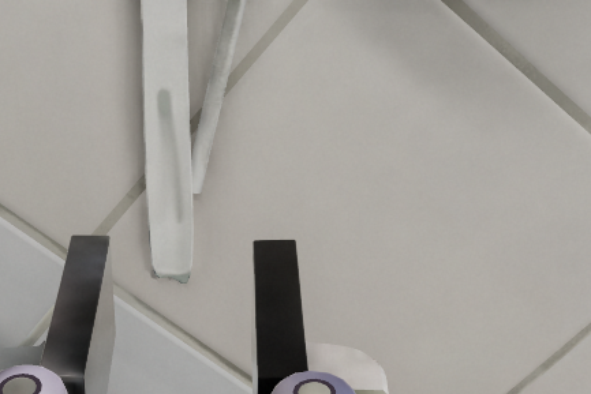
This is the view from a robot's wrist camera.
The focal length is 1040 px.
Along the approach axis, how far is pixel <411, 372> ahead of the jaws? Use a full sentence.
The forward distance from the fingertips along the gripper's pointing direction to pixel <411, 372> is 2 inches.
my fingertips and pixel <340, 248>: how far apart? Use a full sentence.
The gap from the gripper tips to pixel <340, 248> is around 3 inches.
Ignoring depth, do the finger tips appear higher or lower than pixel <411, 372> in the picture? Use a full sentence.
In the picture, the finger tips appear higher than pixel <411, 372>.
